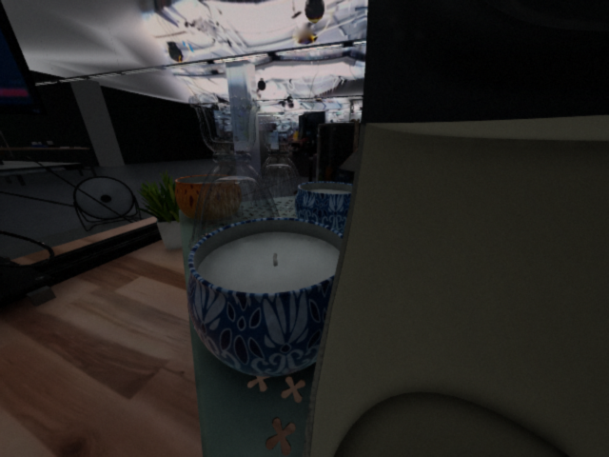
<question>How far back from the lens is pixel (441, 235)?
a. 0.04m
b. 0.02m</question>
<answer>a. 0.04m</answer>
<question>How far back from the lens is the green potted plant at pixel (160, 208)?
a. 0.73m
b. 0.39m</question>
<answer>b. 0.39m</answer>
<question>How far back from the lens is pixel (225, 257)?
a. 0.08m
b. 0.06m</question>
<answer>a. 0.08m</answer>
